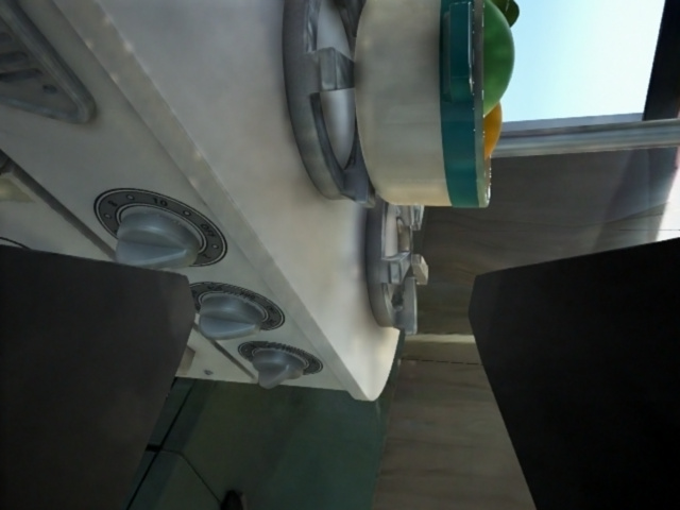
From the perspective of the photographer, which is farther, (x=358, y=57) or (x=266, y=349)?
(x=266, y=349)

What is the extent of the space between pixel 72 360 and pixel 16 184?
180 mm

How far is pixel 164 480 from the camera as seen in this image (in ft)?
4.529

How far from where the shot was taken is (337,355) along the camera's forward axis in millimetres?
305

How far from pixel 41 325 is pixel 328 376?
312 millimetres

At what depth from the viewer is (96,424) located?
0.070 metres

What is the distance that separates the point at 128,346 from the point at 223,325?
0.201 m

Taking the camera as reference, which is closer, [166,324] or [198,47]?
[166,324]

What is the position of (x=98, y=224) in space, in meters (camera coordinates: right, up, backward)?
(-0.110, 0.014, -0.229)

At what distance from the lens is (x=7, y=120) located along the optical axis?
177 millimetres

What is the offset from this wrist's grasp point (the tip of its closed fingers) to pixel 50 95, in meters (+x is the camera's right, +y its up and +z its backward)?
(-0.089, 0.058, -0.047)

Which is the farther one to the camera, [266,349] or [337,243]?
[266,349]

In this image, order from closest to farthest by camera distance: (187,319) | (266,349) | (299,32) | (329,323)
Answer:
(187,319) < (299,32) < (329,323) < (266,349)

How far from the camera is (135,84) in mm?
145

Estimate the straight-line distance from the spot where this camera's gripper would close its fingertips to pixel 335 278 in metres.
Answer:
0.189

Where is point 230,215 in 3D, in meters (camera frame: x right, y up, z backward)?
(-0.042, 0.015, -0.194)

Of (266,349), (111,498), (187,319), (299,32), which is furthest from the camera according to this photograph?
(266,349)

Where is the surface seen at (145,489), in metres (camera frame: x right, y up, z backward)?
(-0.529, -0.636, -1.365)

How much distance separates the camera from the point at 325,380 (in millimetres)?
368

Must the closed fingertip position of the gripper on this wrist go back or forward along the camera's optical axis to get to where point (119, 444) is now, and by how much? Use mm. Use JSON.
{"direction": "back", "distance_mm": 33}

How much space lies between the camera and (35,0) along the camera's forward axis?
133 millimetres

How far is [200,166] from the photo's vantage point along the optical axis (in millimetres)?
172

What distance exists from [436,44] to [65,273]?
0.200 m

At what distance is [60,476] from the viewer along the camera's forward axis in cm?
6.2

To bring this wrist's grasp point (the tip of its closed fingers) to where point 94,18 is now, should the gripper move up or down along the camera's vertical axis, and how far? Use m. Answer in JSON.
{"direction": "up", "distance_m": 0.069}

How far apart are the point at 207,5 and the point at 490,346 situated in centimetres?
14.6

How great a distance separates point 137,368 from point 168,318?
1.4 centimetres
